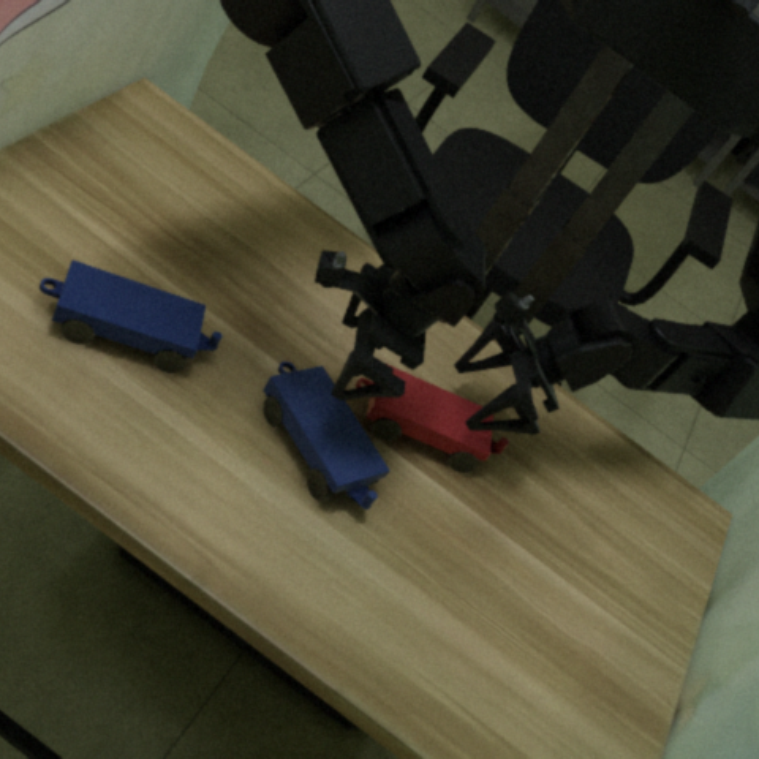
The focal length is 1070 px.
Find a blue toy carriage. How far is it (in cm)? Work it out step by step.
Pixel: (290, 400)
Endpoints: (278, 370), (367, 509)
Apparent span = sqrt((367 - 278)**2 + (509 - 370)**2) = 165 px
True span ~ 18.9 cm
Depth = focal length * true span / apparent span = 1070 * 18.9 / 165 = 122.6 cm
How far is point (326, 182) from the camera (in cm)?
281.0
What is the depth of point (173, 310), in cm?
115.2
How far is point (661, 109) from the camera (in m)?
1.309
